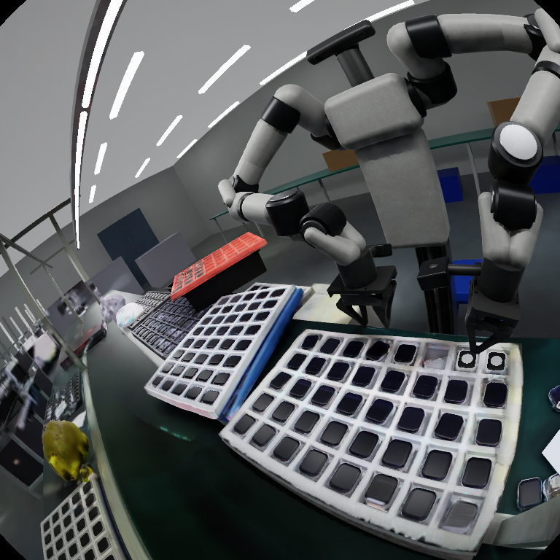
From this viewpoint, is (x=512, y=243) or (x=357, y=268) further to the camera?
(x=357, y=268)

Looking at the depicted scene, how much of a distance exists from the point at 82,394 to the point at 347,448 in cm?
131.3

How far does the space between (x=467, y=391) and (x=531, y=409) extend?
132mm

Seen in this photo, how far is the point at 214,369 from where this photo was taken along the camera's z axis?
24.19 inches

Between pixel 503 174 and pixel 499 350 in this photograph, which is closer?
pixel 503 174

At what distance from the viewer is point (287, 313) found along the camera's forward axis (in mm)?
743

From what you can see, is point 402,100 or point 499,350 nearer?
point 499,350

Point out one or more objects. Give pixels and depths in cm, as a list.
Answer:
- white watch tray [432, 360]: 38.7 cm
- red tray [230, 257]: 112.9 cm

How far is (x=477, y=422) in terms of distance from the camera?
25.5cm

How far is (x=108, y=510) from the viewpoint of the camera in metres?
0.357

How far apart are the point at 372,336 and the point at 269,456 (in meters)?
0.304

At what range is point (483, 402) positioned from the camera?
0.266 meters

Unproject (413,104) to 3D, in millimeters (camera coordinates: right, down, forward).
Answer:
(259, -341, 379)

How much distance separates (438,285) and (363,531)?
0.359m

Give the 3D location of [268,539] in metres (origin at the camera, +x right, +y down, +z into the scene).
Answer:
(-0.018, 0.407, 0.264)

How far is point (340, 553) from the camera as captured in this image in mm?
209

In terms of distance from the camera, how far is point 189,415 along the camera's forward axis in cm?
60.0

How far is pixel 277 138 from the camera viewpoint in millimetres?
541
